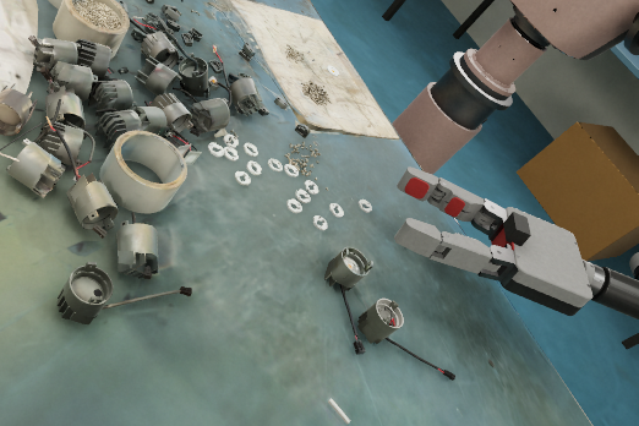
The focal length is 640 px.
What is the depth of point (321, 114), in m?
1.119
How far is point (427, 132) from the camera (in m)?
1.422
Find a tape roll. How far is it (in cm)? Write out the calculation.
Location: (77, 25)
Edges: (59, 7), (125, 34)
Apparent size = √((125 − 59)² + (34 − 7)²) = 71 px
Physical size ≈ 9.4 cm
Depth = focal length × physical size / apparent size = 640 × 9.4 / 71 = 84.7 cm
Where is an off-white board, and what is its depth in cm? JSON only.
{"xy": [289, 76], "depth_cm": 115.4}
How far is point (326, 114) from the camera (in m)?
1.131
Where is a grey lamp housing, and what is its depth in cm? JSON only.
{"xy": [245, 94], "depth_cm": 97.6}
